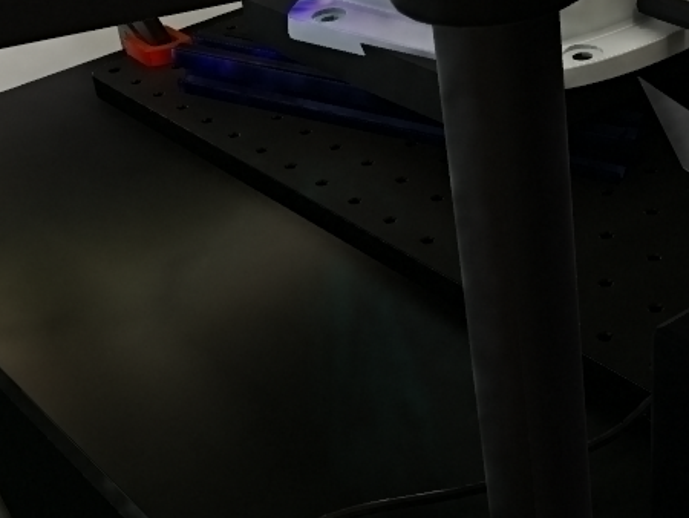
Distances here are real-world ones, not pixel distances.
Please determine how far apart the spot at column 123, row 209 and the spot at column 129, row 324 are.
~10.4 cm
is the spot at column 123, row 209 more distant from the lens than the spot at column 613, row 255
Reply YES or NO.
YES
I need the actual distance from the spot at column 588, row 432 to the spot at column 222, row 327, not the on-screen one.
16.0 cm
